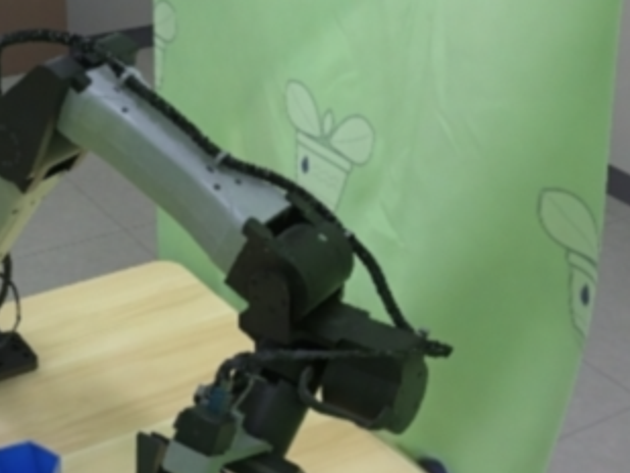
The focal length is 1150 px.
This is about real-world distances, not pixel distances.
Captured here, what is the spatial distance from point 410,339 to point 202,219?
0.173 m

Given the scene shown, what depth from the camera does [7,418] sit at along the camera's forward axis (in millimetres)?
1115

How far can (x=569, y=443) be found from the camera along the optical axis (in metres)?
2.346

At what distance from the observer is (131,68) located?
0.882 metres

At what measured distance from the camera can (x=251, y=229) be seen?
0.808m

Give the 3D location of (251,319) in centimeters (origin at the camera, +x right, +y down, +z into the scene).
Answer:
(-4.6, 6.0, 83.3)

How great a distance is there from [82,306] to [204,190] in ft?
1.723

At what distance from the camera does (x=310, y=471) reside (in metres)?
1.081

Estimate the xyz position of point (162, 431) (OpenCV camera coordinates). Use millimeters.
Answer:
(-151, 192, 1117)

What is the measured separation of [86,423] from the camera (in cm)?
111.9

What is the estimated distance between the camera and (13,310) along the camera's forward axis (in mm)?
1288

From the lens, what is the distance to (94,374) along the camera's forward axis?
3.912ft

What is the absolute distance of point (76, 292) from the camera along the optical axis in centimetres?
133.2

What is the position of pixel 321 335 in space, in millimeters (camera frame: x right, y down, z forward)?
(4, 71, 825)
